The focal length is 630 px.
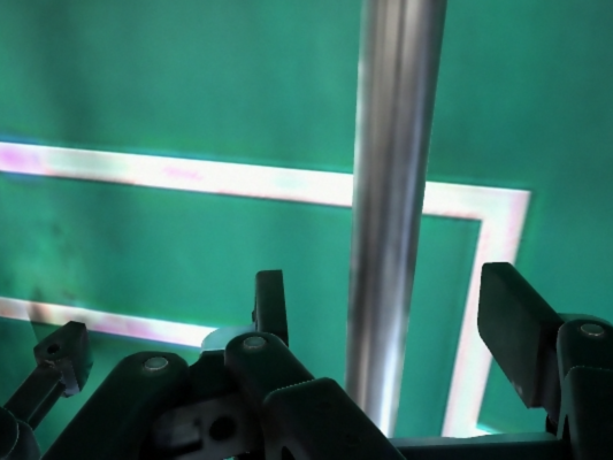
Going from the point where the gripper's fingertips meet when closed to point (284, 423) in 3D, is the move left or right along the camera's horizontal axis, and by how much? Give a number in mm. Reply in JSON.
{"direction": "left", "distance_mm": 23}

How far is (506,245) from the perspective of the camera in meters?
0.230

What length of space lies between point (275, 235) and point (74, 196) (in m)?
0.086

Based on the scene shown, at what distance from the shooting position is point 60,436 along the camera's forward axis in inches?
3.79

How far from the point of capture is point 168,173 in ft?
0.791

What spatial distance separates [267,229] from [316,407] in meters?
0.155

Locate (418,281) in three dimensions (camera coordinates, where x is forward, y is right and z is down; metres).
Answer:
(0.247, 0.044, 0.020)

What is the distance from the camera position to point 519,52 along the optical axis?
0.625ft

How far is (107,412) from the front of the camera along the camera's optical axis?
0.334 ft

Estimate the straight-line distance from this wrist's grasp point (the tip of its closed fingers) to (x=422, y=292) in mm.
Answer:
81

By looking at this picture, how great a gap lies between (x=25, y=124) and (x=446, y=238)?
6.61 inches

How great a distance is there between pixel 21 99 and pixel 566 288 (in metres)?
0.217

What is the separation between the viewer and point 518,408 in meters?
0.276

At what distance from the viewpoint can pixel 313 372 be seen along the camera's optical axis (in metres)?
0.289

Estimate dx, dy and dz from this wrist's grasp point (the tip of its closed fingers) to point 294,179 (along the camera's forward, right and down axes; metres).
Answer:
(0.058, -0.024, -0.036)

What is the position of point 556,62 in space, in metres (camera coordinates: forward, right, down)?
(0.190, 0.075, -0.050)

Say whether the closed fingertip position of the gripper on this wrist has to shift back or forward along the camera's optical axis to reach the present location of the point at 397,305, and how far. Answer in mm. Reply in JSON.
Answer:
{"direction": "back", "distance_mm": 24}

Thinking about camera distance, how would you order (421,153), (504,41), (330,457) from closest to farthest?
(330,457) → (421,153) → (504,41)

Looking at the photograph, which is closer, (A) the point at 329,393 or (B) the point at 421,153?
(A) the point at 329,393

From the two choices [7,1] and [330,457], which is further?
[7,1]

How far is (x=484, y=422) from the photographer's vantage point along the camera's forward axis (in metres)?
0.285

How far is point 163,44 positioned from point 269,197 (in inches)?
2.64

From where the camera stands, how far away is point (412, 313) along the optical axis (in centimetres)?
25.7

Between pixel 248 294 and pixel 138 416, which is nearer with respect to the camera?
pixel 138 416

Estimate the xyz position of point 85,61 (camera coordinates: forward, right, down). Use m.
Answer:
(0.220, -0.079, -0.060)

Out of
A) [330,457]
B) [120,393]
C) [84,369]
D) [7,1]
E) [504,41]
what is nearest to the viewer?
[330,457]

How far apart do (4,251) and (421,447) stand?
24.6 centimetres
